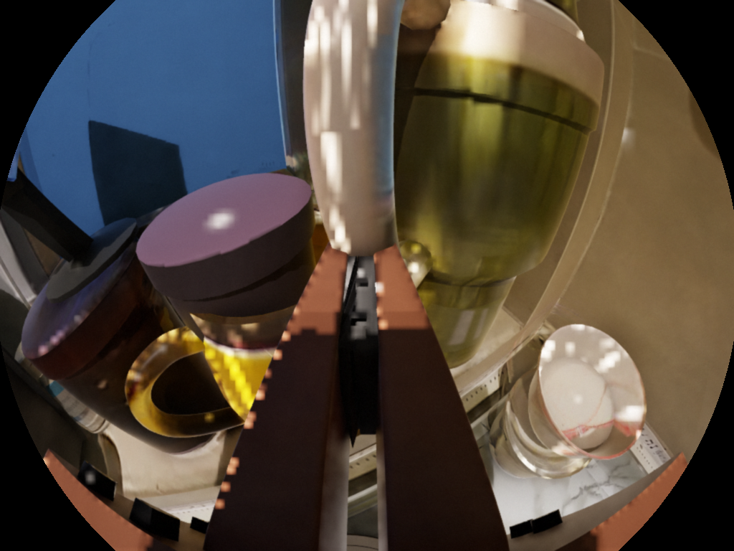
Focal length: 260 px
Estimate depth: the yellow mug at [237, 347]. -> Depth: 2.6 in.
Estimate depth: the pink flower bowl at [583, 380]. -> Depth: 5.7 in.
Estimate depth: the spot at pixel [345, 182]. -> Depth: 1.5 in.
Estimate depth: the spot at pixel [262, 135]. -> Depth: 5.3 in.
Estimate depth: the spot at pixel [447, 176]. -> Depth: 2.6 in.
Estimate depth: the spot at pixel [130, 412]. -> Depth: 2.5 in.
